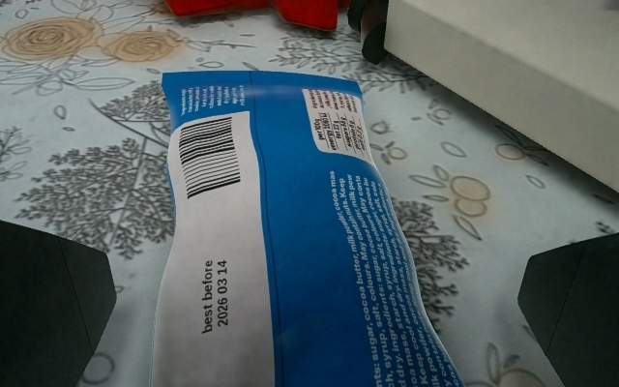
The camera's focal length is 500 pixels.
Which sits in front relative to the camera, the point at (382, 381) or the point at (451, 261)?
point at (382, 381)
How much is the distance from the point at (214, 316) to the point at (234, 108), in centimeters?
6.3
If I'm looking through this camera, how far away is the point at (234, 108), in centimeters?
13.4
